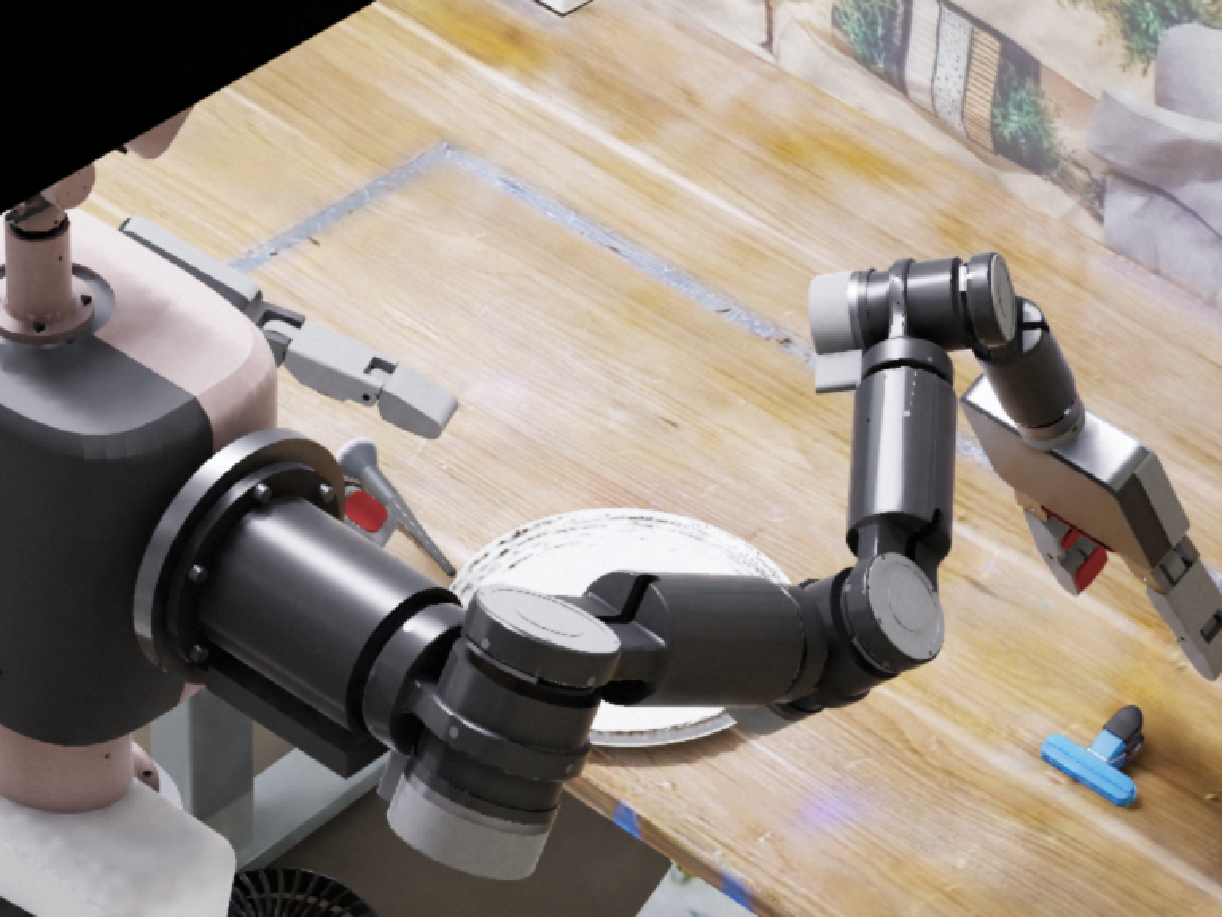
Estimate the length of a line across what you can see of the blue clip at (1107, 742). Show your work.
Actual size ~ 6.6 cm
Endpoints: (1082, 783), (1130, 705)
Size in pixels = sqrt((1130 - 1082)**2 + (783 - 705)**2) = 92 px
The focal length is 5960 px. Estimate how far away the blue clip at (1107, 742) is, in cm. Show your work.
Depth = focal length * actual size / size in pixels = 5960 * 6.6 / 92 = 427.6 cm
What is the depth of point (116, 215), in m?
4.632
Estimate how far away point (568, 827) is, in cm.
539.4
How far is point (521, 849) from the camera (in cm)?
348.8
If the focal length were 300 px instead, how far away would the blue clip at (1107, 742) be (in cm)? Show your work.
Depth = focal length * actual size / size in pixels = 300 * 6.6 / 92 = 21.5 cm
